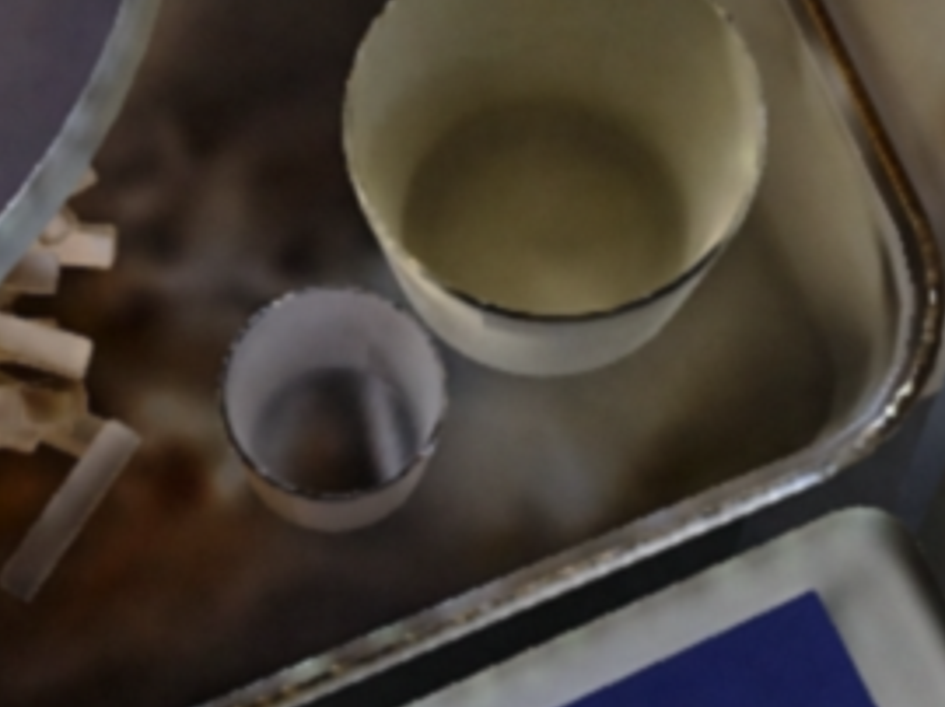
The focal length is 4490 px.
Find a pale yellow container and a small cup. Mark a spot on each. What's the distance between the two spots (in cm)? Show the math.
Pale yellow container: at (519, 78), depth: about 91.6 cm
Small cup: at (316, 369), depth: about 90.5 cm
Offset in the image plane: about 7.1 cm
Depth offset = 91.6 - 90.5 = 1.1 cm
Total distance = sqrt(offset in the image plane^2 + depth offset^2) = sqrt(7.1^2 + 1.1^2) = 7.2 cm
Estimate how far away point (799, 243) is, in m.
0.918
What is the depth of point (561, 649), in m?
0.801
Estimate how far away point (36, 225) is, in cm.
67.6
